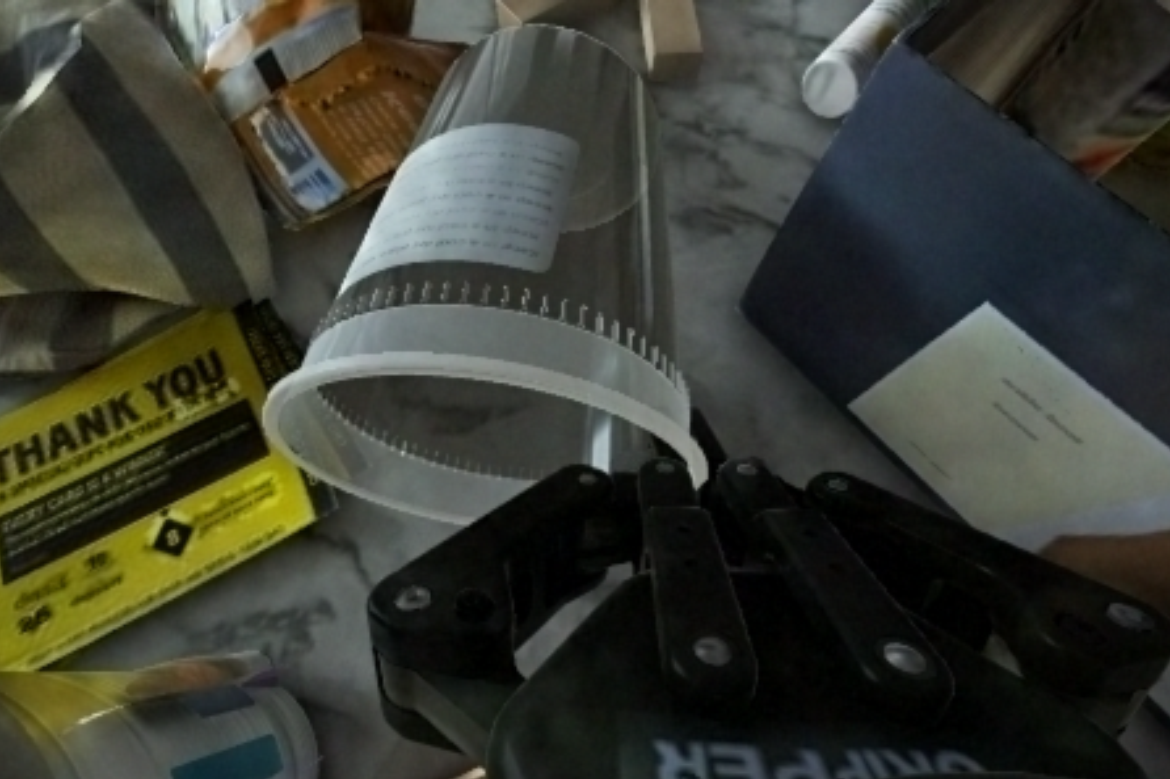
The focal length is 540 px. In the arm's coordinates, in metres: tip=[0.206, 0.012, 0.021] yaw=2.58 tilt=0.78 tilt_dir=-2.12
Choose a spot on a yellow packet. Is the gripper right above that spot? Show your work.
Yellow packet: at (284, 355)
Spot straight below the gripper: (648, 467)
Gap right in the image ≈ -0.148 m
Gap up in the image ≈ 0.044 m
Image right, in the arm's axes = (cos(yaw), sin(yaw)) = (cos(2.58), sin(2.58)) = (-0.846, 0.533)
Image up, in the arm's axes = (-sin(yaw), cos(yaw)) = (-0.533, -0.846)
Move = gap right * image right + gap up * image up = -0.148 * (-0.846, 0.533) + 0.044 * (-0.533, -0.846) = (0.102, -0.116) m
Goal = tip + move = (0.206, 0.012) + (0.102, -0.116) = (0.308, -0.104) m
Distance to move = sqrt(0.102^2 + (-0.116)^2) = 0.154 m
Lined up (within 0.02 m)? 0.154 >= 0.02, so no
